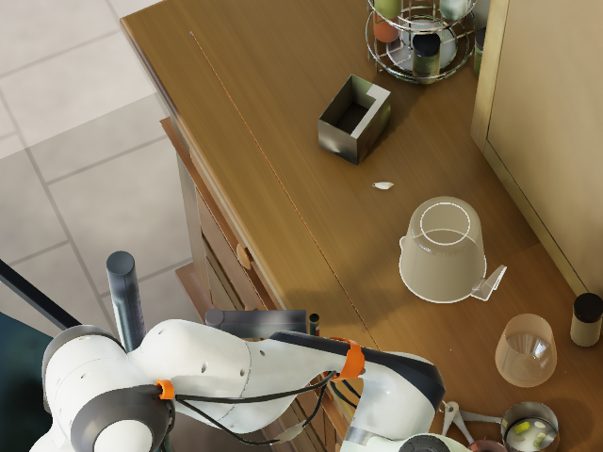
Say how far the steel measuring cups near (x=508, y=423) is from the open box near (x=356, y=131). I need it in meters. Roughly is fine. Answer in a sentence.
=> The estimated distance from the open box near (x=356, y=131) to the steel measuring cups near (x=508, y=423) is 0.5 metres.
Say the depth of the steel measuring cups near (x=508, y=423). I need it in meters. Roughly is fine. Answer in a sentence.
=> The steel measuring cups near (x=508, y=423) sits 3.2 metres from the camera.
Estimate how far from the lens the open box near (x=356, y=131) is. I need it in meters. Roughly is fine. Answer in a sentence.
=> Measured from the camera, the open box near (x=356, y=131) is 3.4 metres away.
